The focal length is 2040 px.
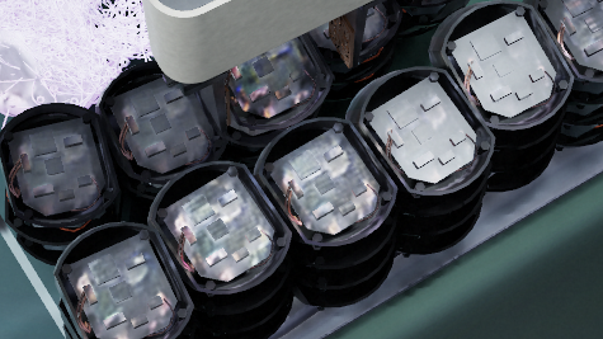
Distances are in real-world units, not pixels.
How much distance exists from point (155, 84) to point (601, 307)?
0.317 metres

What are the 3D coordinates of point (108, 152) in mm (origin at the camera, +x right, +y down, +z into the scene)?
(-116, -10, 1228)

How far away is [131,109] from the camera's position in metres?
1.241

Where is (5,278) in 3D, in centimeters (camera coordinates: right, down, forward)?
(-18.8, 6.9, 130.0)

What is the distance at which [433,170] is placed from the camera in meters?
1.195

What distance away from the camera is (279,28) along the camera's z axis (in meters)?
1.079

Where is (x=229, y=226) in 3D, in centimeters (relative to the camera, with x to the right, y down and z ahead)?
(-4.2, 3.3, 117.8)

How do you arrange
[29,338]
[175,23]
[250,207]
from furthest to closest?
[29,338] > [250,207] > [175,23]

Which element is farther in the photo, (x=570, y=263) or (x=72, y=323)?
(x=570, y=263)

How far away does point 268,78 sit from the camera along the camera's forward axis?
1.217 m

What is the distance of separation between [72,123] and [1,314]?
0.457ft

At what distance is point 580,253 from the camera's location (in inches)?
51.65

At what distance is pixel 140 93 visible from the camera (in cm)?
124.3

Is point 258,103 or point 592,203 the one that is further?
point 592,203

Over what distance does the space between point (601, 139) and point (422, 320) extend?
16.4 centimetres

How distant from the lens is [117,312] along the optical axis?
1.159 m

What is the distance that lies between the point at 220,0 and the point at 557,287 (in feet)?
1.264

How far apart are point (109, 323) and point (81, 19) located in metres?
0.273

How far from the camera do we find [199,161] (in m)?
1.251

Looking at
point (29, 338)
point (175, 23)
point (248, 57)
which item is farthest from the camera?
point (29, 338)

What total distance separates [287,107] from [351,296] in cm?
14.1

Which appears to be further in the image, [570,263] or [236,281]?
[570,263]

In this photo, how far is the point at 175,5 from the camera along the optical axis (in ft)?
3.335
